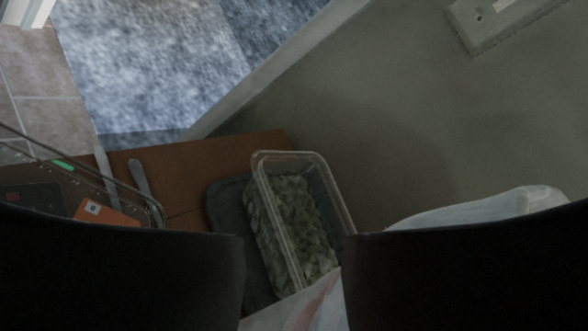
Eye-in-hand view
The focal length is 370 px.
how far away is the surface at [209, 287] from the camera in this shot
The surface at [209, 287] has a depth from the camera of 54 millimetres.
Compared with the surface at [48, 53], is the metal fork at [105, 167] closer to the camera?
yes
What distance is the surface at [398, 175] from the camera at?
The photo places the surface at [398, 175] at a depth of 535 millimetres.
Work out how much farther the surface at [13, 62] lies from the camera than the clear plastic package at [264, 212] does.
The depth of the surface at [13, 62] exceeds that of the clear plastic package at [264, 212] by 808 millimetres.
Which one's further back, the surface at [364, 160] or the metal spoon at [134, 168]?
Ranking the surface at [364, 160] and the metal spoon at [134, 168] by depth, the farther comes out as the surface at [364, 160].
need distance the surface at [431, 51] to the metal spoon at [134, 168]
The surface at [431, 51] and the metal spoon at [134, 168] are 390 millimetres apart.
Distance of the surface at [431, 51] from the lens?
The camera sees the surface at [431, 51] at a depth of 483 millimetres.
